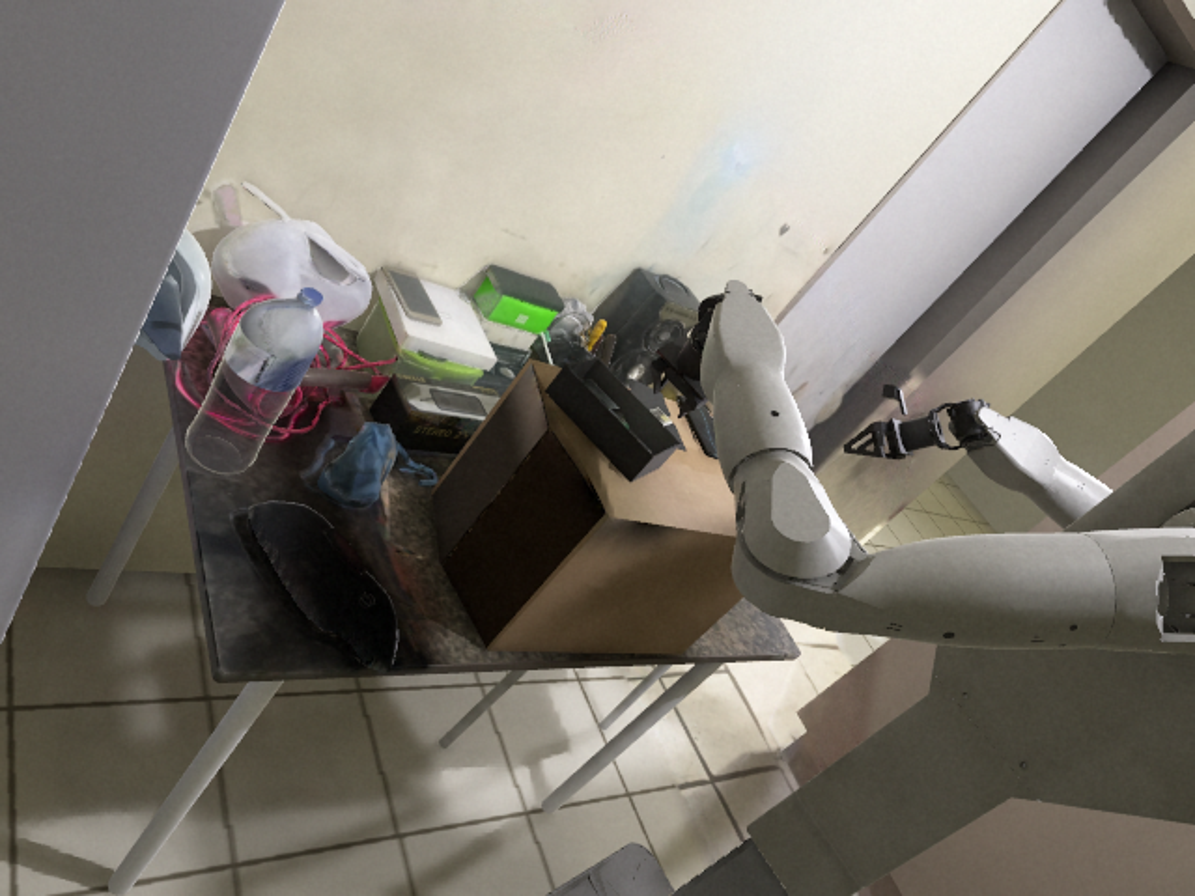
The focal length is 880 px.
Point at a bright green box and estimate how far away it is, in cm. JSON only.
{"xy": [510, 310], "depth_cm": 168.6}
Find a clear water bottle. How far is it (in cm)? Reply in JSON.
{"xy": [238, 413], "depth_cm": 113.8}
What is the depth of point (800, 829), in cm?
132.3
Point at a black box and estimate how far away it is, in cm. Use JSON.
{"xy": [643, 426], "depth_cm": 130.4}
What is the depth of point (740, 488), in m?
0.960
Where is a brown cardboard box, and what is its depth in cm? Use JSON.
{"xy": [564, 523], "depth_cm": 118.1}
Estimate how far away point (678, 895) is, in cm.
148.9
